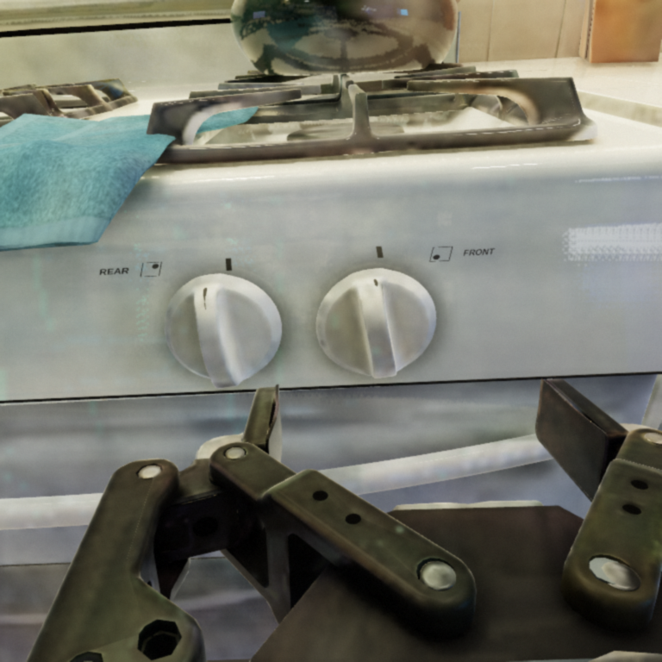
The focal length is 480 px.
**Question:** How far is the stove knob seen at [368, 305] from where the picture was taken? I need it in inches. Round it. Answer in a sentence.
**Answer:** The stove knob seen at [368, 305] sits 8 inches from the camera.

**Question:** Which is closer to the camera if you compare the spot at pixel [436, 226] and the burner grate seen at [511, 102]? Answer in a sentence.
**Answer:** Comparing the spot at pixel [436, 226] and the burner grate seen at [511, 102], the smaller distance from the camera belongs to the spot at pixel [436, 226].

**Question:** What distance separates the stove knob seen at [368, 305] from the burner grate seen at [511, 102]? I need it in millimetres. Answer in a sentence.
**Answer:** The 3D distance between the stove knob seen at [368, 305] and the burner grate seen at [511, 102] comes to 238 millimetres.

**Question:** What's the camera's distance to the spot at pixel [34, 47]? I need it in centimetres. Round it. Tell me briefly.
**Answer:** The depth of the spot at pixel [34, 47] is 68 centimetres.

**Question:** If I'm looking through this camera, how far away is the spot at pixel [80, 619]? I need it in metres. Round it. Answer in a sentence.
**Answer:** The spot at pixel [80, 619] lies at roughly 0.07 metres from the camera.

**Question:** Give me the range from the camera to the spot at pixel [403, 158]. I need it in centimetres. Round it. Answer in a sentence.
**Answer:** The distance between the lens and the spot at pixel [403, 158] is 26 centimetres.

